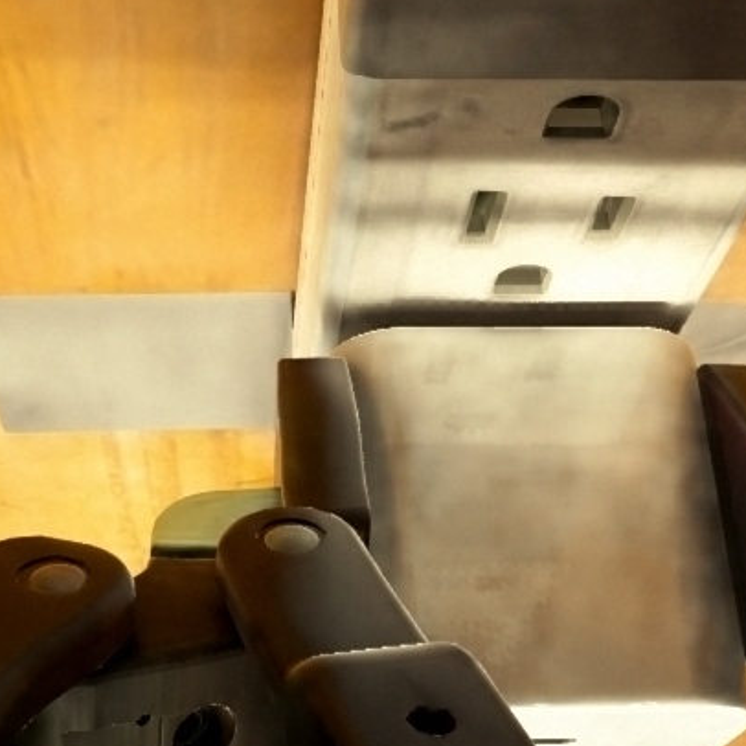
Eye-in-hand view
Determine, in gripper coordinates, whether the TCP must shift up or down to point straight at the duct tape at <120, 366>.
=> It's down.
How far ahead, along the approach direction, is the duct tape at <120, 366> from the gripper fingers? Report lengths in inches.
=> About 2.6 in, forward only.
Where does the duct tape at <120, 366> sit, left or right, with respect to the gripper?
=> Going by the photo, left.
